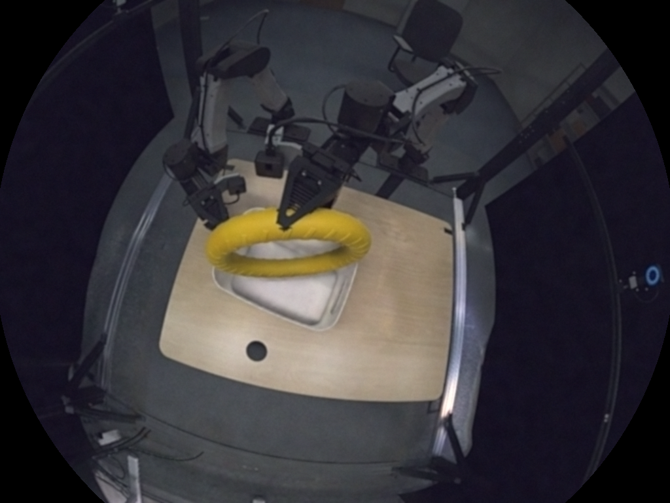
**In this picture, how far from the camera is the yellow ring located at <259, 232>?
A. 38.1 centimetres
B. 26.3 centimetres**
B. 26.3 centimetres

**Estimate depth: the spot at pixel <123, 340>.
A. 41.0 centimetres
B. 83.1 centimetres**
B. 83.1 centimetres

**The spot at pixel <380, 488> — depth?
A. 87.3 centimetres
B. 53.3 centimetres**
A. 87.3 centimetres

**How far into the scene is the spot at pixel <203, 205>, counting from the camera?
A. 77.3 centimetres
B. 40.5 centimetres**
B. 40.5 centimetres

**Please verify whether the lens is less than 70 centimetres from the spot at pixel <167, 211>.
A. Yes
B. No**
B. No

**Could you estimate how far the spot at pixel <297, 110> is from the camera?
A. 33.8 centimetres
B. 161.2 centimetres
C. 351.8 centimetres
D. 73.9 centimetres**
B. 161.2 centimetres

